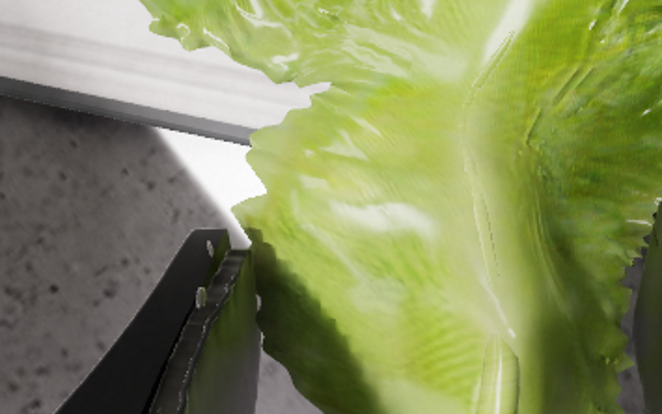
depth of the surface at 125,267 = 23.5 cm
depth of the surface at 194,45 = 14.3 cm
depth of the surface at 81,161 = 23.7 cm
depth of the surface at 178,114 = 22.3 cm
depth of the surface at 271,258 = 13.6 cm
